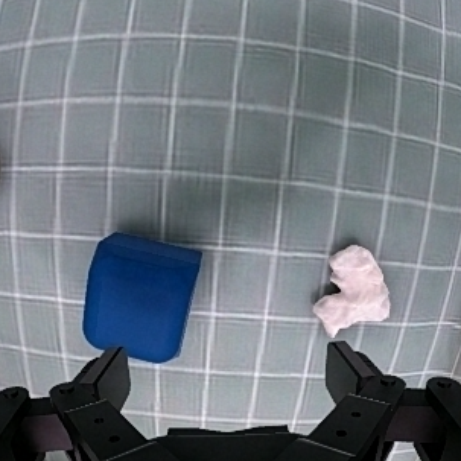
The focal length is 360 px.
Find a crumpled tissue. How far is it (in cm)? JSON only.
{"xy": [362, 282], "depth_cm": 23.2}
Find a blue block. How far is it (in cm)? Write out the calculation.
Location: (149, 303)
Endpoints: (86, 286), (189, 310)
Size in pixels = √((189 - 86)² + (310 - 286)²) = 106 px
Actual size ≈ 6.0 cm
Depth = focal length × actual size / size in pixels = 360 × 6.0 / 106 = 20.4 cm
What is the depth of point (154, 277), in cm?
18.6
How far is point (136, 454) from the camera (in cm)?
6.2
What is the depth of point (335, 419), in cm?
7.7
